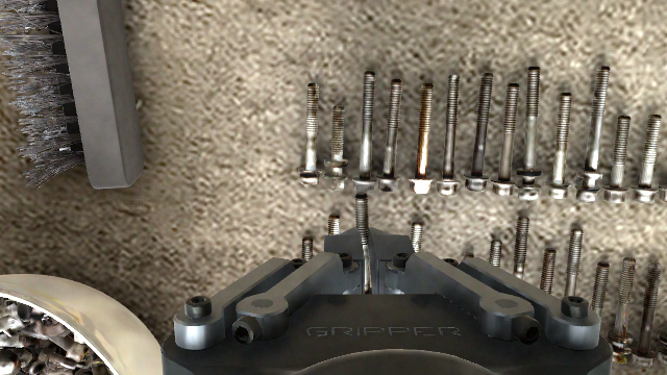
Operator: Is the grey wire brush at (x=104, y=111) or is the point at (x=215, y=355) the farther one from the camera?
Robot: The grey wire brush at (x=104, y=111)
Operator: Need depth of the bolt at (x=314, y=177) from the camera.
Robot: 0.25 m
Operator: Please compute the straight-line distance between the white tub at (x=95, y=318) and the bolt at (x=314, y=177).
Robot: 0.10 m
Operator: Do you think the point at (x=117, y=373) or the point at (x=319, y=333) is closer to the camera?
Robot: The point at (x=319, y=333)
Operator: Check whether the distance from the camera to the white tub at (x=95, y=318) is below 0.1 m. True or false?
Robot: False
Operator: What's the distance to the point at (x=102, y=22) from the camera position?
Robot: 0.21 m
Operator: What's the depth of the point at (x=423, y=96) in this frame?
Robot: 0.24 m
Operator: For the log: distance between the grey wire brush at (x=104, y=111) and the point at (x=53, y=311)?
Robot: 0.08 m
